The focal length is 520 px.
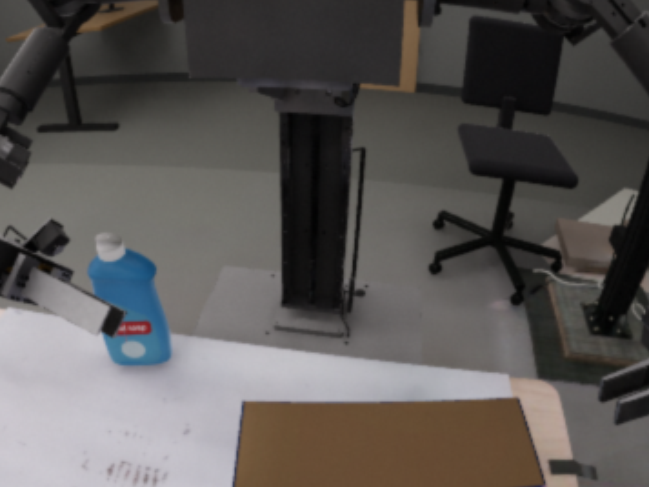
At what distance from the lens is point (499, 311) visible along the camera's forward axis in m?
1.799

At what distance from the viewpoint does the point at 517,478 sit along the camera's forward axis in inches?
13.93

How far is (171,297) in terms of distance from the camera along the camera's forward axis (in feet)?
5.874

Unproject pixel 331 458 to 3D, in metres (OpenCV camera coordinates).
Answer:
(0.008, 0.161, 0.366)

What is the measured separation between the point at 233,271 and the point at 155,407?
813 mm

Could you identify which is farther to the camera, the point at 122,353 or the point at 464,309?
the point at 464,309

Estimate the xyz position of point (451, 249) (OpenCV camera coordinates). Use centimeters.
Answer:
(48.6, 2.0, 194.4)

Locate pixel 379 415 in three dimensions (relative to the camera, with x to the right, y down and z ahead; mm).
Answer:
(46, 138, 404)

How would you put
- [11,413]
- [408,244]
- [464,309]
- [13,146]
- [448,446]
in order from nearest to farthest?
[448,446] → [11,413] → [13,146] → [464,309] → [408,244]

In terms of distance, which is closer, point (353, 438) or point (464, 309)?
point (353, 438)

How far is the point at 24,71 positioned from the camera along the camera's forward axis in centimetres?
65.9

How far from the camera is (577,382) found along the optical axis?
151.1cm

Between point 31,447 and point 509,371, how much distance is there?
1.412m

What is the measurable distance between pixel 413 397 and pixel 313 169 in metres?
0.530

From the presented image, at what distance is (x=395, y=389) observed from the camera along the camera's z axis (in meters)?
0.641

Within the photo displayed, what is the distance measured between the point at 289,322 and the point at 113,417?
66.1cm

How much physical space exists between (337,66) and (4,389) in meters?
0.624

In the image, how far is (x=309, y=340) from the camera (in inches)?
46.62

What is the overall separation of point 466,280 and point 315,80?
4.692 feet

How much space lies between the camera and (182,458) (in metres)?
0.535

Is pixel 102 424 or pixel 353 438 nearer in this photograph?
pixel 353 438

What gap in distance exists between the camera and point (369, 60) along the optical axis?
64.1cm

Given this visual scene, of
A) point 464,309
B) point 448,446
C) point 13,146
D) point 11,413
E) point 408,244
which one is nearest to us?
point 448,446
